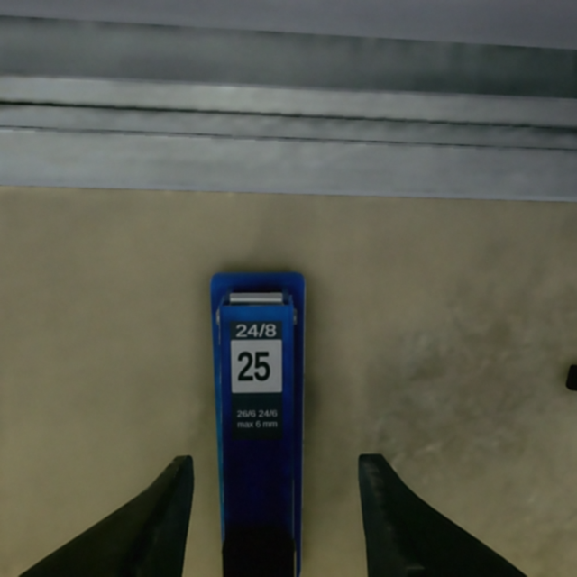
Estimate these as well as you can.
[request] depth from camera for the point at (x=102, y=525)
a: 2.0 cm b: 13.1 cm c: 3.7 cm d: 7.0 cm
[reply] b
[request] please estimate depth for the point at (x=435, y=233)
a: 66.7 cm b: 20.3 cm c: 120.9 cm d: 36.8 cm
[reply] b
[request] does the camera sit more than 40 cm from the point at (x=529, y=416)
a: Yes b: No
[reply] b
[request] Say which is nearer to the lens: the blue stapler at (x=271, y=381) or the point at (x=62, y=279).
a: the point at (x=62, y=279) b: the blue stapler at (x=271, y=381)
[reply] b
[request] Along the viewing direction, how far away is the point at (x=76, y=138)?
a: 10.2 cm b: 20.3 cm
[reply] b
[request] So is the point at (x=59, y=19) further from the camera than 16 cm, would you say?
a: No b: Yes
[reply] b
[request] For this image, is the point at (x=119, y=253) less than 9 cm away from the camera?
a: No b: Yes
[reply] a
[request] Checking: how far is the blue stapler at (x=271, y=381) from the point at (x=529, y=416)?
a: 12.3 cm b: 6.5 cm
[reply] a
